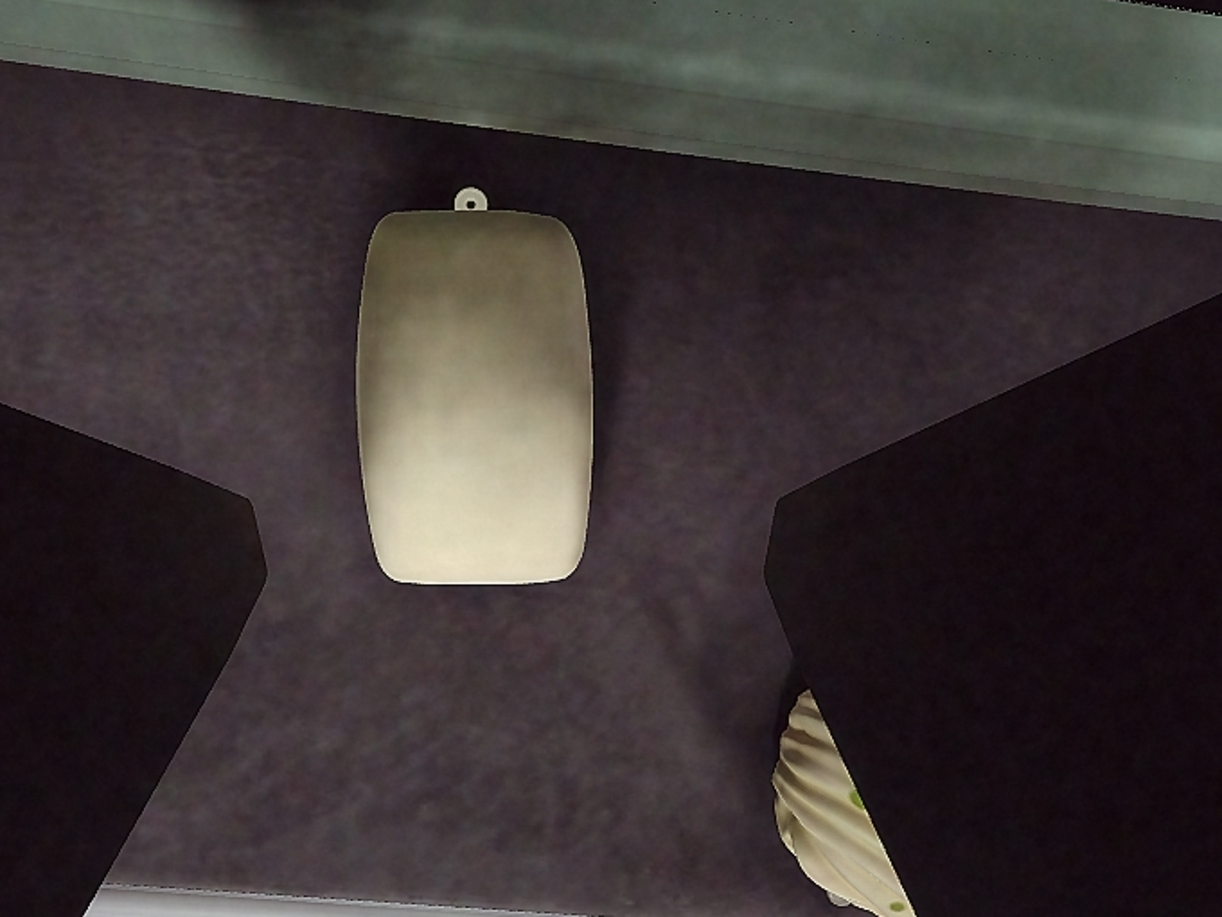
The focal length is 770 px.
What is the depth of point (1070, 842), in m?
0.043
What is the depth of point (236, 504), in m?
0.086
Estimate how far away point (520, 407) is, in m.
0.109
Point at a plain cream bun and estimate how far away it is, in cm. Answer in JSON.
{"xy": [451, 380], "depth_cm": 10.9}
